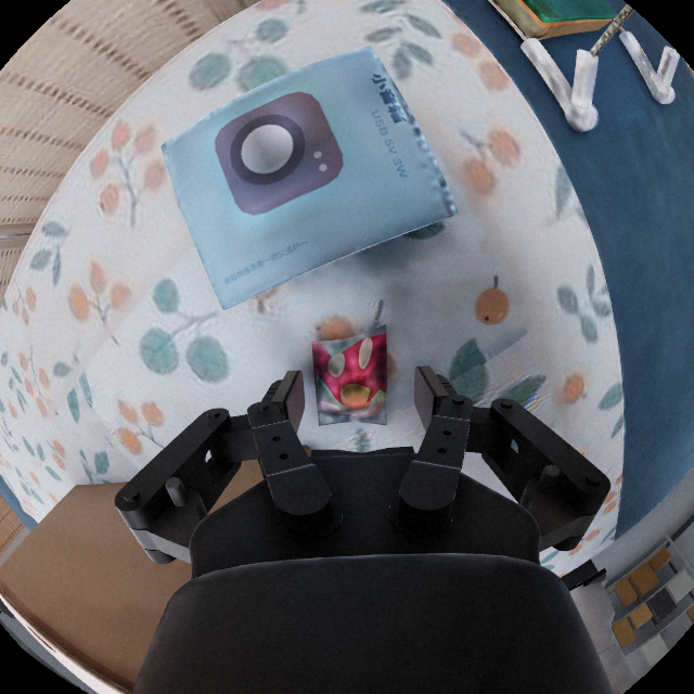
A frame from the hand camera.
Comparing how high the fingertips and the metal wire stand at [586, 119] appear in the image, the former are lower.
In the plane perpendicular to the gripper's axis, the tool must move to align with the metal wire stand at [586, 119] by 5.5 inches to the right and 6.5 inches up.
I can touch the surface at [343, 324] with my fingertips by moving 0.3 inches to the left, 1.0 inches up and 1.1 inches forward.
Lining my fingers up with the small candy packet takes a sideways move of 0.3 inches to the left.
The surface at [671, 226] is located 11.7 inches from the end effector's fingertips.
